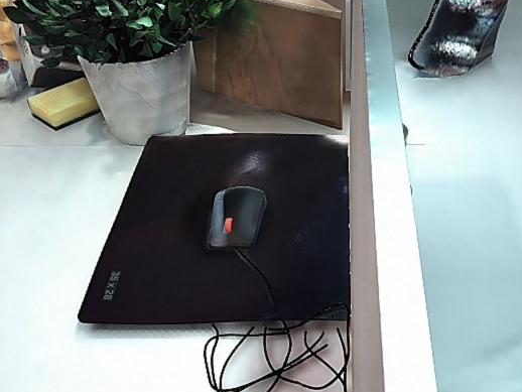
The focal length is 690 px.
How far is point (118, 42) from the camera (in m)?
0.907
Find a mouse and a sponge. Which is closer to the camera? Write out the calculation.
Mouse: at (247, 212), depth ≈ 81.6 cm
Sponge: at (80, 107), depth ≈ 106.6 cm
Comparison: 81.6 < 106.6
Closer to the camera: mouse
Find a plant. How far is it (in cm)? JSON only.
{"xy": [147, 33], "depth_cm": 83.6}
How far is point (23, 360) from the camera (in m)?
0.711
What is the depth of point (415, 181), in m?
0.937
